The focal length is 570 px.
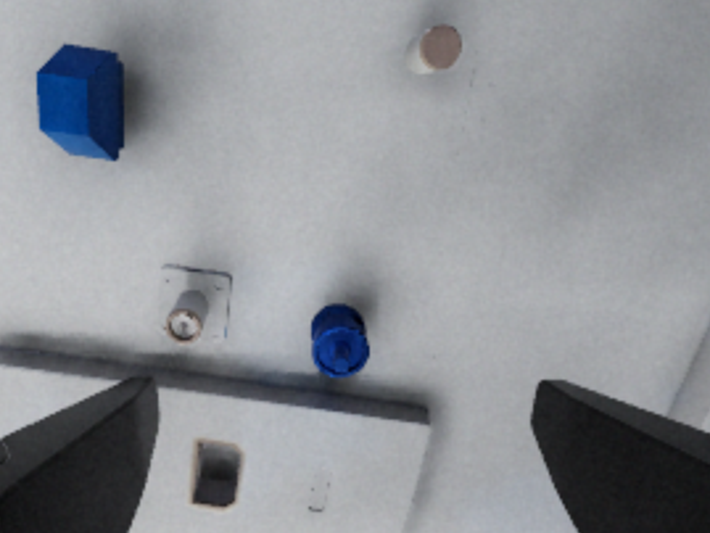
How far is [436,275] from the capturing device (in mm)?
146

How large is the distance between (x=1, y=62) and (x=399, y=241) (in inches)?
3.79

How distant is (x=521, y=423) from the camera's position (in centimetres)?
15.9

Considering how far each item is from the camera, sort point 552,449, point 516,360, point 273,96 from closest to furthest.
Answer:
point 552,449, point 273,96, point 516,360

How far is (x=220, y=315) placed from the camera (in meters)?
0.141

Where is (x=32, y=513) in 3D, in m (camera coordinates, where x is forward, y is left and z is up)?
(0.059, 0.037, -0.028)

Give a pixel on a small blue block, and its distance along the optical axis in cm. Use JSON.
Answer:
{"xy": [88, 98], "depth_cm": 10.4}

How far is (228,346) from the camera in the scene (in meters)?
0.145

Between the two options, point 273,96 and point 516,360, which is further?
point 516,360

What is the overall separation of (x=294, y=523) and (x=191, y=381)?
5.0cm

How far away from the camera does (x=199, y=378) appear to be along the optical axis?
0.145 m

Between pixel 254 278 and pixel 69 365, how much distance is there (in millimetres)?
52

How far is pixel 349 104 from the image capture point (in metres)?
0.133

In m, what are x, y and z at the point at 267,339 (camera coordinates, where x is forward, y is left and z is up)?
(0.146, 0.023, -0.019)

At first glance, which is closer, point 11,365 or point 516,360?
point 11,365

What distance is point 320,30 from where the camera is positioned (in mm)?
129

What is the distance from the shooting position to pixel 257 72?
13.0 centimetres

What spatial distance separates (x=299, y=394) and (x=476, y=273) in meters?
0.054
